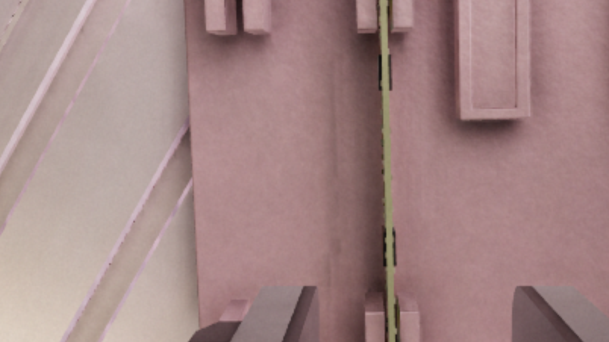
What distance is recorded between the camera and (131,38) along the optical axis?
11.56 inches

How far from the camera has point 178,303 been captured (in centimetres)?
30.0

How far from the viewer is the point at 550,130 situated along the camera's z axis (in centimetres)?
28.4

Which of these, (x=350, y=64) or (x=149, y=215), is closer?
(x=350, y=64)

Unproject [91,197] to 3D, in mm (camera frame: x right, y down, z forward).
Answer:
(-60, 8, 299)

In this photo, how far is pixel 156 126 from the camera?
296 millimetres

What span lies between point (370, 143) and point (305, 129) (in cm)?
1.8

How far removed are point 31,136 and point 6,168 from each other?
0.039 feet

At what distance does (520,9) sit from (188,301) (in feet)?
0.407

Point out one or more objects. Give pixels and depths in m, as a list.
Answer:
- green memory module (387, 79): 0.260 m

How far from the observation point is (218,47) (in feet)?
0.942

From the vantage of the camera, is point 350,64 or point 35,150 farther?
point 35,150

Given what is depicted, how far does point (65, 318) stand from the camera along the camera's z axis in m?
0.302

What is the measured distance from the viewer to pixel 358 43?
285 mm

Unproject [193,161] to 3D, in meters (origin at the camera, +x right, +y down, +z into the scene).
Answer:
(-0.031, -0.003, 0.291)

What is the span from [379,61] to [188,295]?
0.297 feet

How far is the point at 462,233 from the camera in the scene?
288 millimetres
